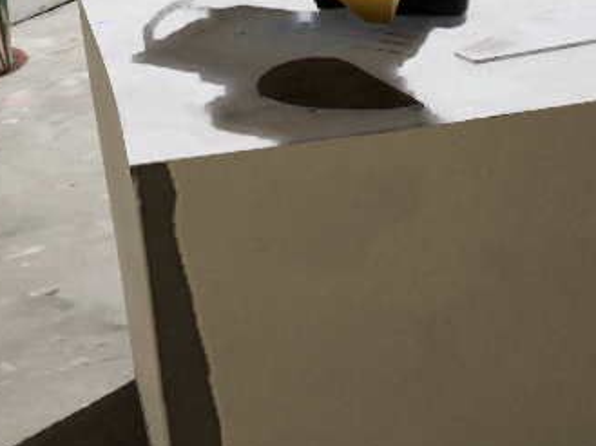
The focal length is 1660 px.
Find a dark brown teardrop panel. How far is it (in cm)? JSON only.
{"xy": [328, 89], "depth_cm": 84.6}
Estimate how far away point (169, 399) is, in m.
0.850
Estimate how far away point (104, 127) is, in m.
1.018
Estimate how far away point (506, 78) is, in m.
0.839
